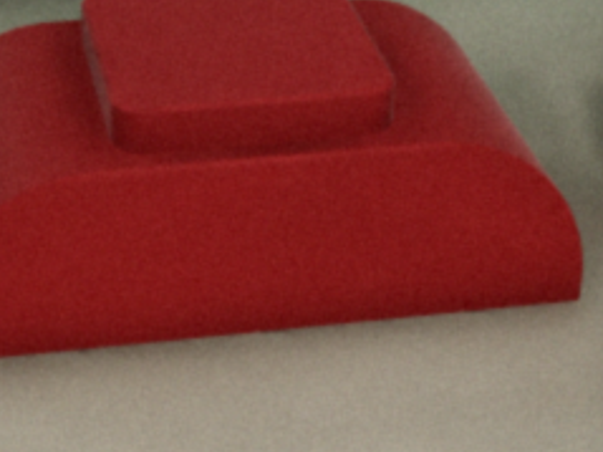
**Question:** From this vantage point, how far off is the arched red block at <336, 175>?
[a] 2.3 cm
[b] 4.5 cm
[c] 16.7 cm
[d] 8.6 cm
**Answer:** [c]

**Question:** Estimate the camera's range to the point at <351, 34>.
[a] 17.5 cm
[b] 11.8 cm
**Answer:** [a]

**Question:** Checking: how far is the arched red block at <336, 175> from the point at <251, 193> in centimetres?
**Answer:** 0.8 cm

**Question:** The point at <450, 119> is how far from the camera?
[a] 17.2 cm
[b] 121.8 cm
[c] 33.0 cm
[d] 63.4 cm
**Answer:** [a]

**Question:** Give me the range from the camera to the point at <359, 324>.
[a] 12.6 cm
[b] 17.7 cm
**Answer:** [b]

**Question:** Report the depth value at the point at <541, 276>.
[a] 17.8 cm
[b] 10.3 cm
**Answer:** [a]

**Question:** Depth of the point at <251, 193> from the viewer?
[a] 8.9 cm
[b] 16.5 cm
**Answer:** [b]

**Question:** Need depth of the point at <107, 29> from the camera.
[a] 17.5 cm
[b] 32.1 cm
[c] 9.5 cm
[d] 59.0 cm
**Answer:** [a]

